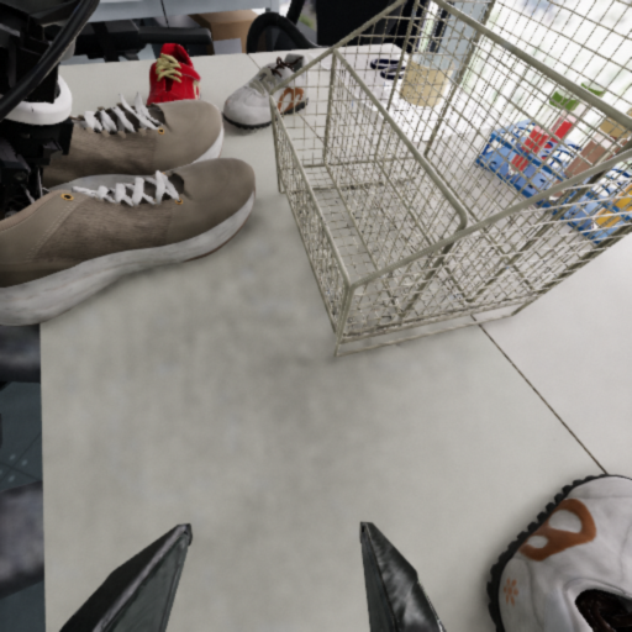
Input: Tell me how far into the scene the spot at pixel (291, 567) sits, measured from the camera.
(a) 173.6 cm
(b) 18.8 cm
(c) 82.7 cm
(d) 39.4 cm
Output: b
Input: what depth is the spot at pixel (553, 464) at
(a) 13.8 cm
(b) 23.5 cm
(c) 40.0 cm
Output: b
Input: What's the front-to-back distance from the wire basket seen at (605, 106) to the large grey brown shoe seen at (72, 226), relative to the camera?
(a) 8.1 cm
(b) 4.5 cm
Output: a
